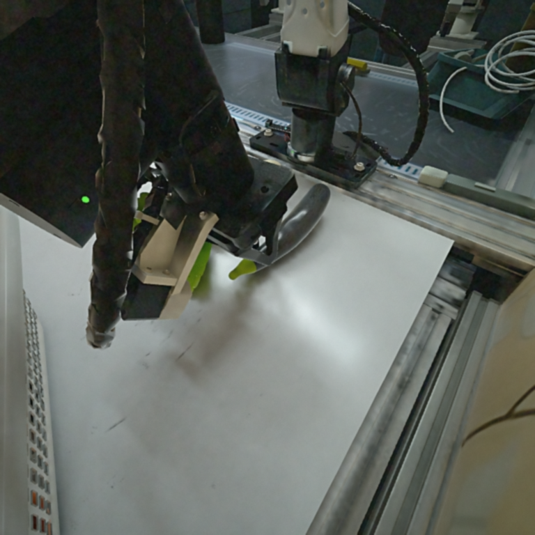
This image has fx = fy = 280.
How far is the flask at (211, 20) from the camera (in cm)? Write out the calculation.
True span ≈ 7.9 cm
Endpoints: (197, 22), (223, 20)
Span in pixels = √((223 − 197)² + (22 − 20)²) = 26 px
Distance = focal length × true span / span in pixels = 280 × 7.9 / 26 = 85.1 cm
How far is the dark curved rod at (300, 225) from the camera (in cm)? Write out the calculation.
True span ≈ 3.0 cm
Endpoints: (288, 215), (309, 233)
Span in pixels = √((309 − 288)² + (233 − 215)²) = 28 px
Distance = focal length × true span / span in pixels = 280 × 3.0 / 28 = 30.0 cm
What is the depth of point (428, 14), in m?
1.345
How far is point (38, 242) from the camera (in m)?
0.327
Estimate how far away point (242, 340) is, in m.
0.248
